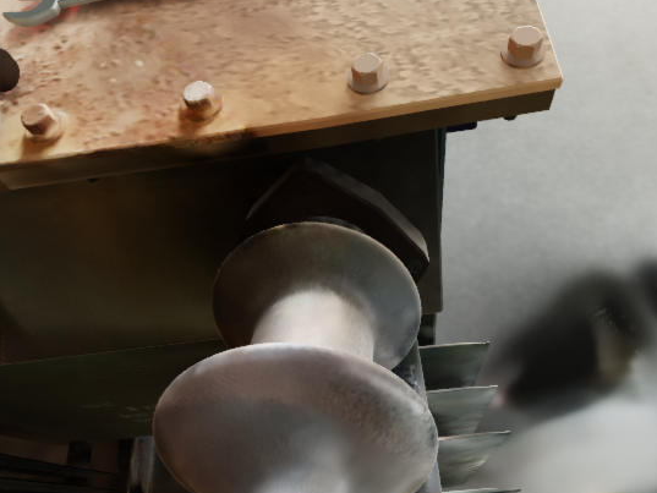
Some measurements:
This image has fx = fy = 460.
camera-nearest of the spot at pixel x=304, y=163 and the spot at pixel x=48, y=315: The spot at pixel x=304, y=163
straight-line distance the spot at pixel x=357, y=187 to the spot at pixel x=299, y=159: 0.044 meters
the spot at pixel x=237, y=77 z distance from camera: 0.297 meters
